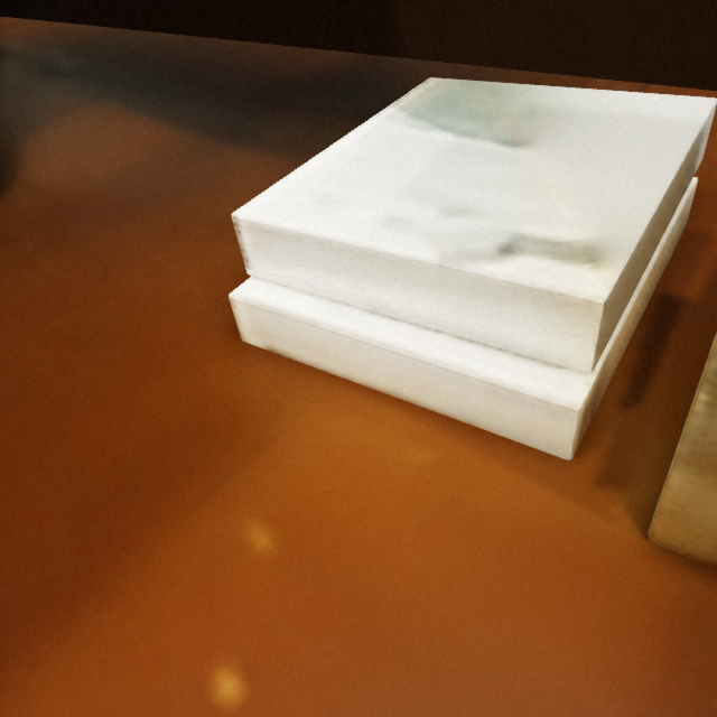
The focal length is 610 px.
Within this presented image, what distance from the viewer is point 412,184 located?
204 millimetres

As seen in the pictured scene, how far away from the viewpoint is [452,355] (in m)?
0.175

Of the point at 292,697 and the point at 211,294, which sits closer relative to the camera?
the point at 292,697

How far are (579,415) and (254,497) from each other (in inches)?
3.55

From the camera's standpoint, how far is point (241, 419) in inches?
7.66

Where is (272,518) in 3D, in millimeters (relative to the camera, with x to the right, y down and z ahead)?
(-23, 43, 165)

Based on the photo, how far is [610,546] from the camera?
14.7cm

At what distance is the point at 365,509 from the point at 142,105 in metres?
0.408

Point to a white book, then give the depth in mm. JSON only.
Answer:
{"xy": [557, 408], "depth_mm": 158}

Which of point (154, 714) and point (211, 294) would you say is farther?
point (211, 294)

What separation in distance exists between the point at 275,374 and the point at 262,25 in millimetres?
458

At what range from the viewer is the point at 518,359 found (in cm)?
17.1

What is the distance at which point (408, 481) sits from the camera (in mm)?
169

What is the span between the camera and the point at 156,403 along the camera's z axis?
0.205 meters

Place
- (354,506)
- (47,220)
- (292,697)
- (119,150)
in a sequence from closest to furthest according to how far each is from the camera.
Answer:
(292,697), (354,506), (47,220), (119,150)

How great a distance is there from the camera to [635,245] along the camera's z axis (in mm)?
163

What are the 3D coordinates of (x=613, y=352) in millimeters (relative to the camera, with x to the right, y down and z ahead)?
(73, -2, 176)

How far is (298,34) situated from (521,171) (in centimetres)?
40.5
